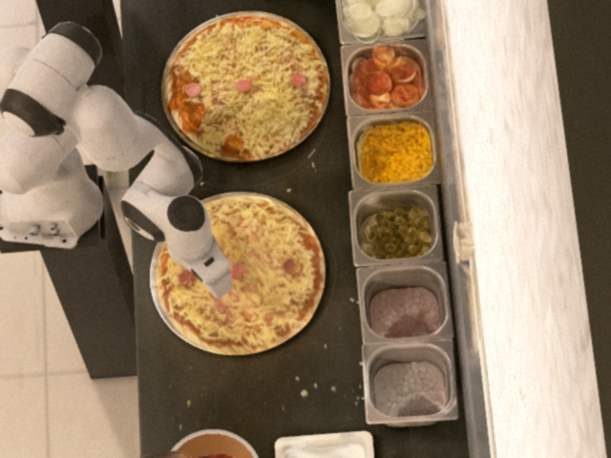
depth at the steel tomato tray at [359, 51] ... 4.48 m
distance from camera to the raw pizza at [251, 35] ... 4.59 m
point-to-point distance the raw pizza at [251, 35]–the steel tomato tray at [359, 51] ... 0.25 m
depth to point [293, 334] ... 4.34 m
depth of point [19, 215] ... 4.37 m
